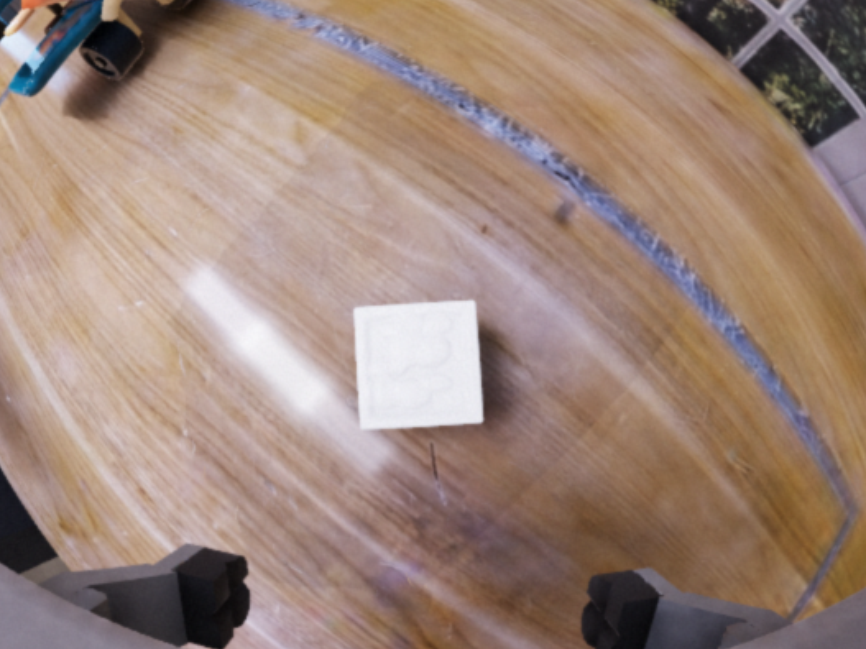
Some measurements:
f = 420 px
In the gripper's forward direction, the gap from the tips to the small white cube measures 93 millimeters.
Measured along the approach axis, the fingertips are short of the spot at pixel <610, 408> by 150 millimeters.
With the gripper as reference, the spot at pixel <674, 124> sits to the right.
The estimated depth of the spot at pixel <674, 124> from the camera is 240 millimeters.
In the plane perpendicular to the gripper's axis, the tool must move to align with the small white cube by 4 millimeters right and 48 millimeters up.
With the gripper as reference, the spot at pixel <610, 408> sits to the right.
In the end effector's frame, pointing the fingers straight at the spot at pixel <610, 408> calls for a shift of 115 millimeters right and 33 millimeters up.
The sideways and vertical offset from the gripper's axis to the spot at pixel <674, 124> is 198 millimeters right and 245 millimeters up.
